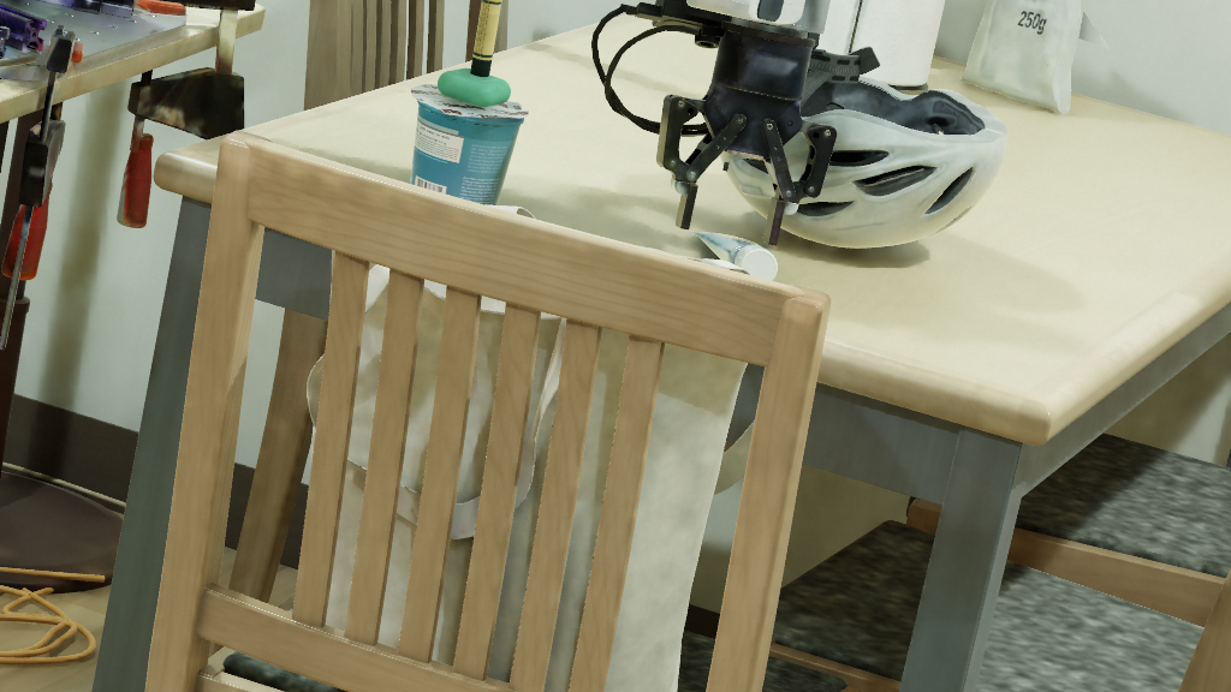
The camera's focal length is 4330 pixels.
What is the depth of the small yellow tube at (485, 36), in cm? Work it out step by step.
Physical span ≈ 5.2 cm
Edge pixels: (479, 76), (489, 14)
Apparent span = √((489 - 479)² + (76 - 14)²) = 63 px
Distance = focal length · physical span / apparent span = 4330 · 5.2 / 63 = 357.4 cm
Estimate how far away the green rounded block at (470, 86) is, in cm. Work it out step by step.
Physical span ≈ 5.8 cm
Edge pixels: (440, 76), (508, 99)
Apparent span = √((508 - 440)² + (99 - 76)²) = 72 px
Distance = focal length · physical span / apparent span = 4330 · 5.8 / 72 = 348.8 cm
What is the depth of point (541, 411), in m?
3.109
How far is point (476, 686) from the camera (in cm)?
320.4
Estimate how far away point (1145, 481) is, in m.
4.376
